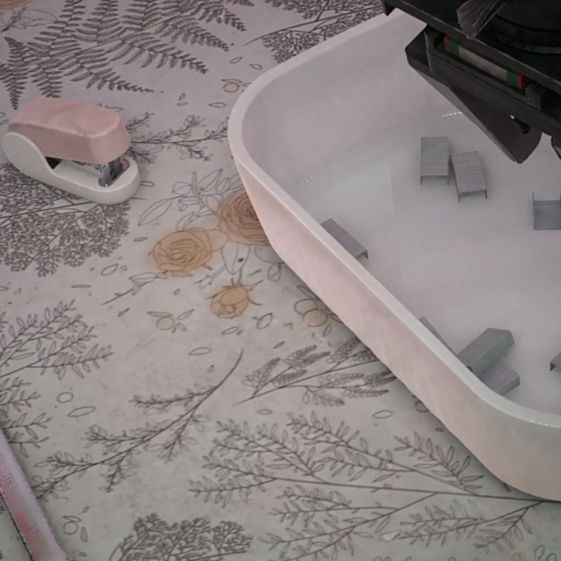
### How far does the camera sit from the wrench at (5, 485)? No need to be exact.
about 66 cm

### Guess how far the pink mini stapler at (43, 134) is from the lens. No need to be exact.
about 77 cm

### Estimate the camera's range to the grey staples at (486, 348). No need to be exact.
about 67 cm

